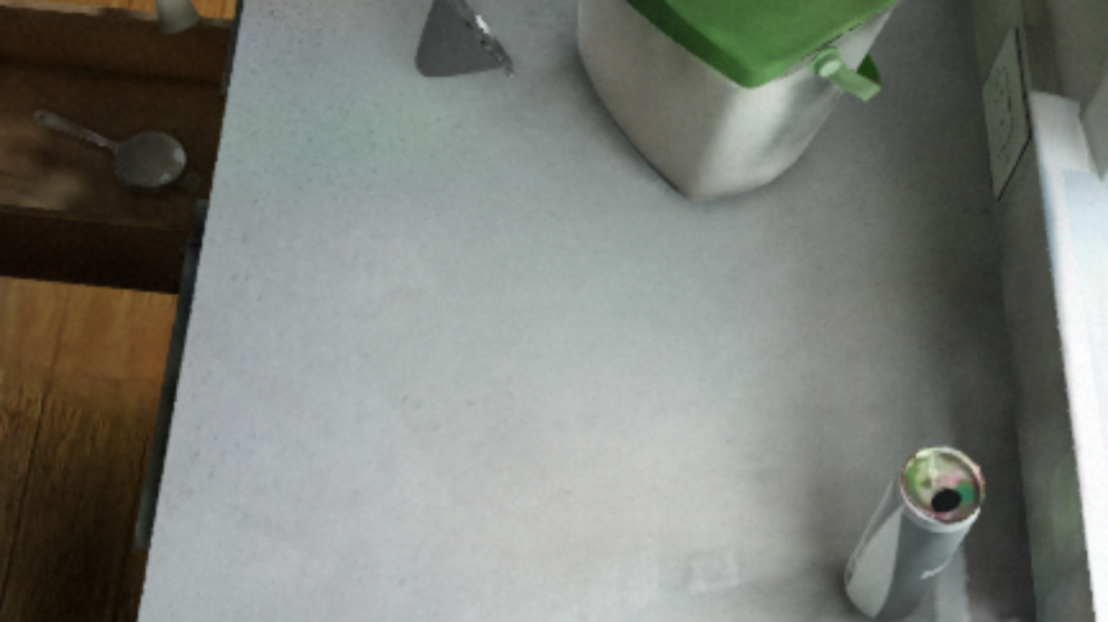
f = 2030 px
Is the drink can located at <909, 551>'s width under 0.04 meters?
no

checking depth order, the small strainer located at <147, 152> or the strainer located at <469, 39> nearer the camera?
the strainer

